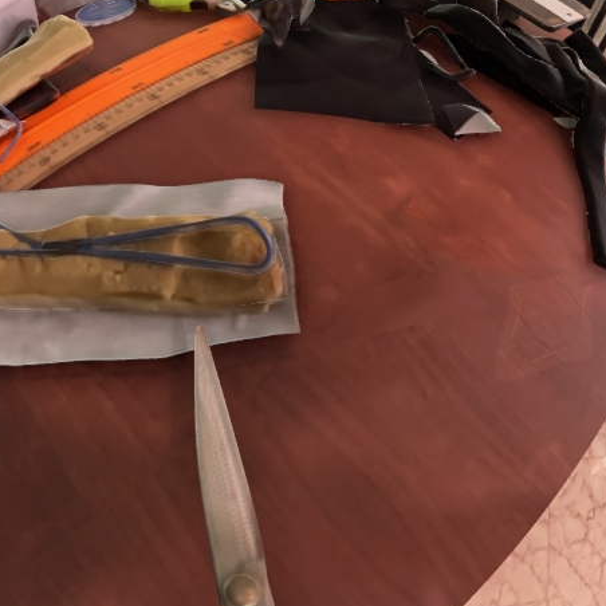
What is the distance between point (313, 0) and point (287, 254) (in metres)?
0.252

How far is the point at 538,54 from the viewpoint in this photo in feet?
1.161

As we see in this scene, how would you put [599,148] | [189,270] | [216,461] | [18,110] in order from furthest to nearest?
[599,148] → [18,110] → [189,270] → [216,461]

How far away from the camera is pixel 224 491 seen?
145 millimetres

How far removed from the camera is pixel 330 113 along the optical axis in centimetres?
33.2

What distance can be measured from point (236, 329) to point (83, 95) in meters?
0.257

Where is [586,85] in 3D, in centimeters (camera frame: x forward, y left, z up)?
(34.8, -28.1, 21.4)

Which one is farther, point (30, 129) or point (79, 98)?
point (79, 98)

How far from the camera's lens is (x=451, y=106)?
13.65 inches

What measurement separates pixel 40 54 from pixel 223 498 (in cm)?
34.9

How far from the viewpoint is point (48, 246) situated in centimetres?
22.2

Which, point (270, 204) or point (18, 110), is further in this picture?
point (18, 110)

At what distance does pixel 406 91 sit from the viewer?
0.358 metres

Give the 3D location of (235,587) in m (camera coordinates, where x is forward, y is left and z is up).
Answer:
(0.127, 0.020, -0.094)

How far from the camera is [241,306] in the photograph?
239mm

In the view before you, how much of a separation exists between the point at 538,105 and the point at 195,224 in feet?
1.213

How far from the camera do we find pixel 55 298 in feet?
0.715
